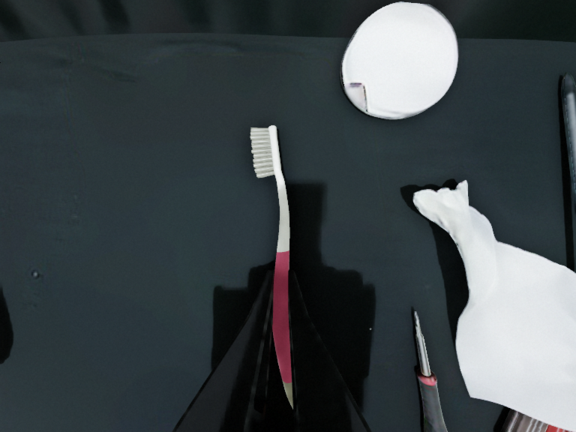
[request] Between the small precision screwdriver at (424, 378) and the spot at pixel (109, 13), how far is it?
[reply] 29.4 cm
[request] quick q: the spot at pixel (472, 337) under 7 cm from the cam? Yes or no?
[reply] no
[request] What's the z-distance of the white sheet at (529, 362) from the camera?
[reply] 11.6 cm
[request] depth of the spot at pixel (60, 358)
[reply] 12.5 cm
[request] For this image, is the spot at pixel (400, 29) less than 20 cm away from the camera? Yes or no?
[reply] yes
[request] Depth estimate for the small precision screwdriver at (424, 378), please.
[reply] 12.1 cm
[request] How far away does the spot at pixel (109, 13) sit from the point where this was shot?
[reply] 11.2 cm
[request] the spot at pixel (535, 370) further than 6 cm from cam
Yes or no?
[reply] yes
